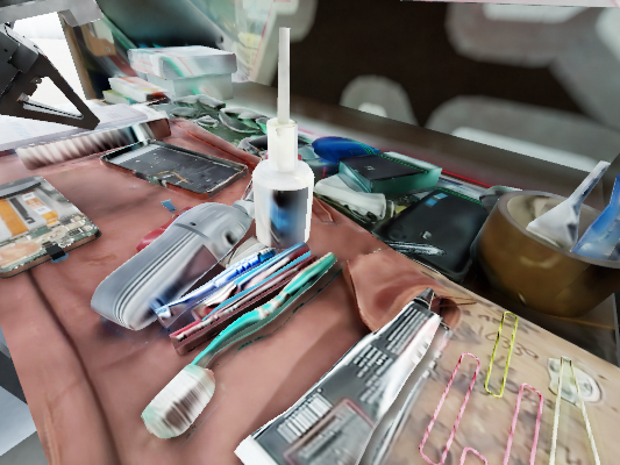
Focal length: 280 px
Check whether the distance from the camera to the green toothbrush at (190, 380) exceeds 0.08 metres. Yep.
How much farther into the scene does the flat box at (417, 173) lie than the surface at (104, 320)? 0.17 metres.
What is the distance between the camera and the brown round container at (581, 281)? 0.20 metres.
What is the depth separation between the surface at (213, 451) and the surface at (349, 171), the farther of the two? 0.22 metres.
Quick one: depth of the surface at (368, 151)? 0.39 metres.
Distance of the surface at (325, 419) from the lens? 0.14 metres.
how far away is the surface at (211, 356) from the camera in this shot 0.16 metres.
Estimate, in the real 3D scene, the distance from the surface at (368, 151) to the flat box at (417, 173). 0.08 metres.
